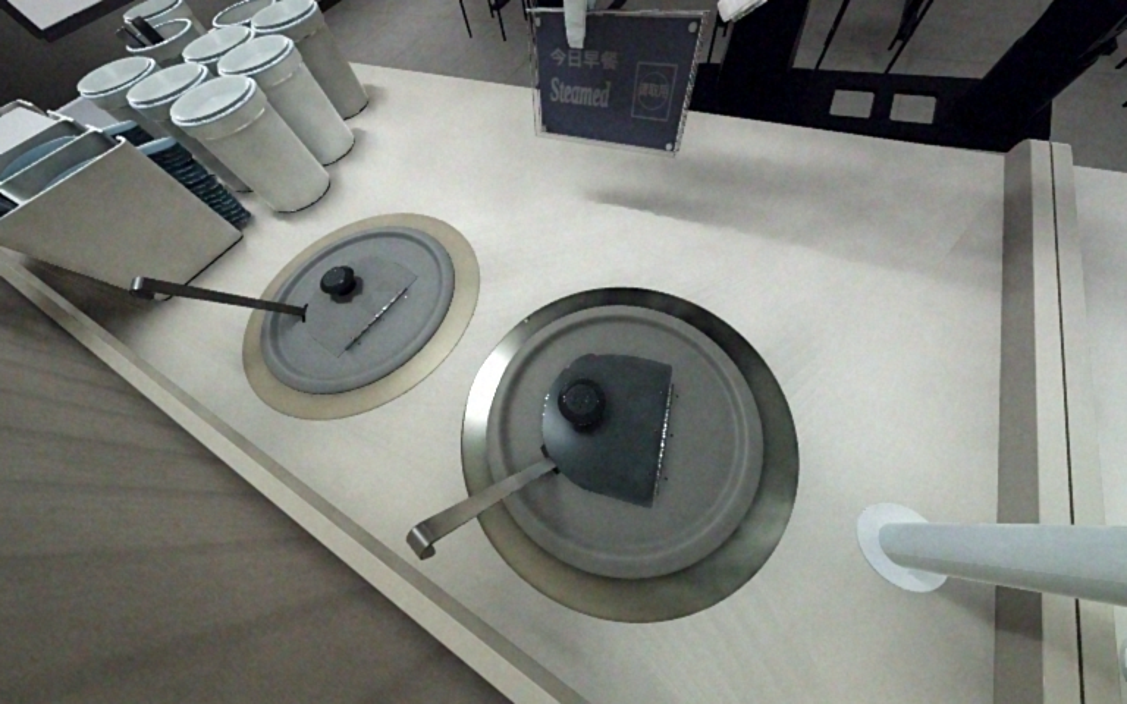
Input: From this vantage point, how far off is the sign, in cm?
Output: 31.1 cm
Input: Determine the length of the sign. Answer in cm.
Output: 16.3 cm
